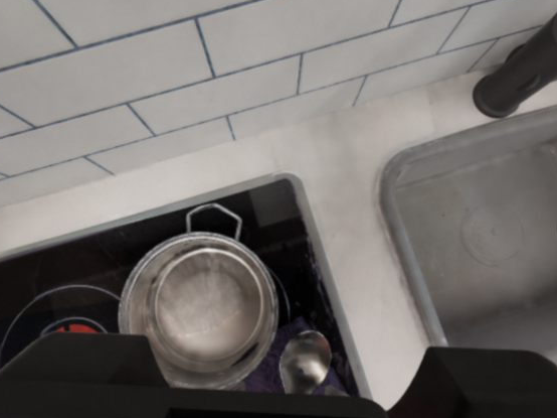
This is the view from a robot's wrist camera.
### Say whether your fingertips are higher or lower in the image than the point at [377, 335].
lower

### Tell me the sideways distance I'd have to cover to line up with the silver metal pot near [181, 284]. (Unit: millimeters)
left 77

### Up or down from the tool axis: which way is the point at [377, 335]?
down

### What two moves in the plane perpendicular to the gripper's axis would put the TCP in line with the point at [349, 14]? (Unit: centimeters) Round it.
right 3; up 18

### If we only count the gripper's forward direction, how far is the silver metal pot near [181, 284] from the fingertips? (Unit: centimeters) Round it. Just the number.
7

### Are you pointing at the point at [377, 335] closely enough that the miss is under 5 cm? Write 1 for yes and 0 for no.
0

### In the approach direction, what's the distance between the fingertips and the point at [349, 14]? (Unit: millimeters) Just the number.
66

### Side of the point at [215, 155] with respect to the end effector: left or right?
left

